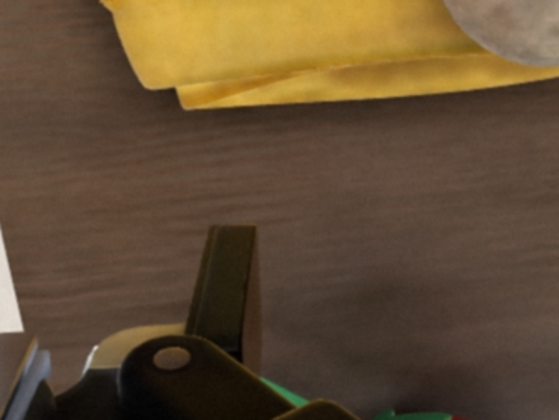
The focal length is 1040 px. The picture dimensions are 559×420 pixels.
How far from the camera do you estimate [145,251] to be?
0.25 m

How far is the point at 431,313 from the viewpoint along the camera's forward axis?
25.9cm

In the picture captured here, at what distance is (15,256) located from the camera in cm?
25.4

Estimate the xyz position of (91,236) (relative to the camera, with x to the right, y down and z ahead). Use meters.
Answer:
(-0.045, 0.006, 0.252)

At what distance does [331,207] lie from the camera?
0.25 meters

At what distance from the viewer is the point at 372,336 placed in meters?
0.26

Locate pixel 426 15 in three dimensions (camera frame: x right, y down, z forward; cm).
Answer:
(2.8, -3.8, 19.9)

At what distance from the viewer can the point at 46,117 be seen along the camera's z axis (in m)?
0.24

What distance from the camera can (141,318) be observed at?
26.1cm

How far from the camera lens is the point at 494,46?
0.587 feet

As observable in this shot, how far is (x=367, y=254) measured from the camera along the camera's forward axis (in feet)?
0.83

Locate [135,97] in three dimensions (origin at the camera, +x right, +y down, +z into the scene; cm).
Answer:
(-3.3, -2.6, 23.7)
